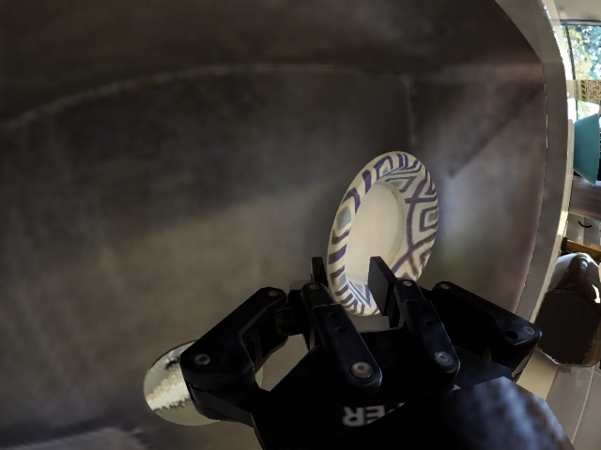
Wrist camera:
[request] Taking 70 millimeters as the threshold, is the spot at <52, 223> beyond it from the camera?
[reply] yes
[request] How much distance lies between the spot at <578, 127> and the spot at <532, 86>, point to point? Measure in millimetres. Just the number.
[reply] 484
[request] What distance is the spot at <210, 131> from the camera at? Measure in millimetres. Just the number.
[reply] 159
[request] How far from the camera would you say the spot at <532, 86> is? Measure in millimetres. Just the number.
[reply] 143
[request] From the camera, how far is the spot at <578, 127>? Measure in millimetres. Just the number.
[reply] 344
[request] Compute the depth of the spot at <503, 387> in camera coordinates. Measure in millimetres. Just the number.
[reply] 33
